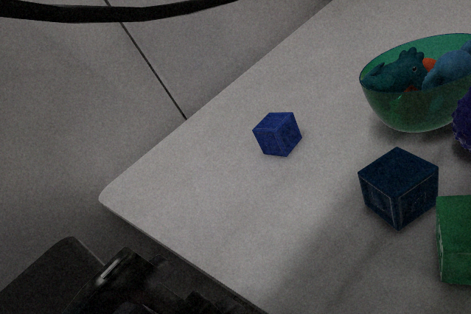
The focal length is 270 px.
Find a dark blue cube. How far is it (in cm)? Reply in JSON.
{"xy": [396, 189], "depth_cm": 25.8}
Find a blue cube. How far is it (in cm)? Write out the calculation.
Pixel: (281, 134)
Edges: (258, 144), (297, 124)
Apparent span = sqrt((297 - 258)^2 + (144 - 124)^2) = 44 px
True span ≈ 7.5 cm
Distance from the camera = focal length * true span / apparent span = 270 * 7.5 / 44 = 46.0 cm
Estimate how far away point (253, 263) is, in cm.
32.8
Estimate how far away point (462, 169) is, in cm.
31.1
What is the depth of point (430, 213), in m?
0.29
